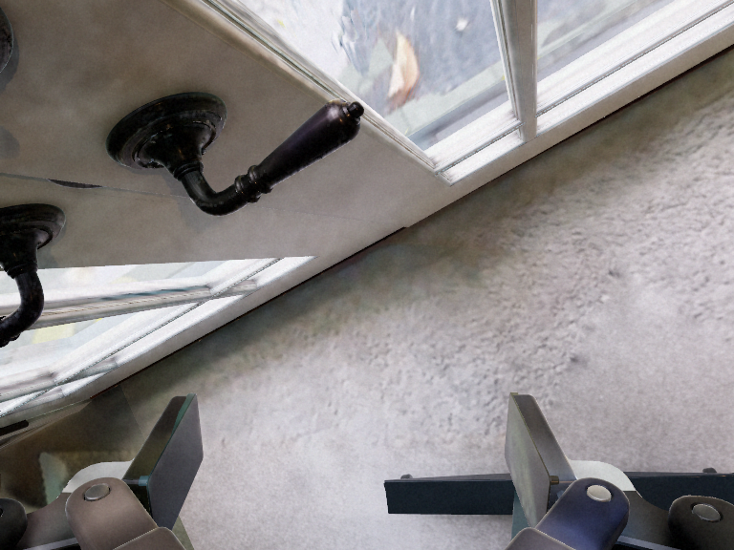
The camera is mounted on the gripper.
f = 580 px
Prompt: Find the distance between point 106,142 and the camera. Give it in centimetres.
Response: about 30.2 centimetres

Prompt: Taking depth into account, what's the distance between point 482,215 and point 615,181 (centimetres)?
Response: about 25.2 centimetres

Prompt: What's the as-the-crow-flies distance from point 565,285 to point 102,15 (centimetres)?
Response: about 102.5 centimetres

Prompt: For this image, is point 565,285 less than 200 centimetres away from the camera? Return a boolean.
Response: true

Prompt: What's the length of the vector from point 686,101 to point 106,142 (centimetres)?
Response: about 105.4 centimetres

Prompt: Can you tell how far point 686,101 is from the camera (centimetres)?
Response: about 103.8 centimetres

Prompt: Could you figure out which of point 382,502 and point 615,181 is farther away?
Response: point 382,502

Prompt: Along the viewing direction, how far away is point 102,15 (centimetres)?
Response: about 21.8 centimetres

